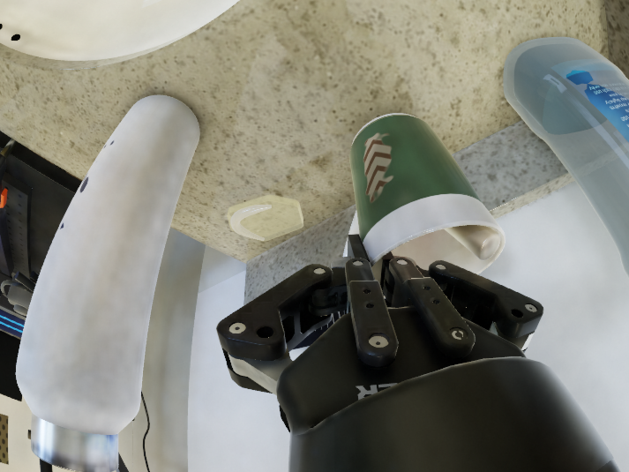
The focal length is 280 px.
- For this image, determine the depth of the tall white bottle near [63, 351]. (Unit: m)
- 0.077 m.
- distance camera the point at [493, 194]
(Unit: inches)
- 8.3 in.
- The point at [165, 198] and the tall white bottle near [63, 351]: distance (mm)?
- 109 mm.
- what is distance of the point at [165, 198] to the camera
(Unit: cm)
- 15.9 cm.
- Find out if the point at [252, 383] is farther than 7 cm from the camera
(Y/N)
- Y.
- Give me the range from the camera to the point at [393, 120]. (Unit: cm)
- 17.9 cm.
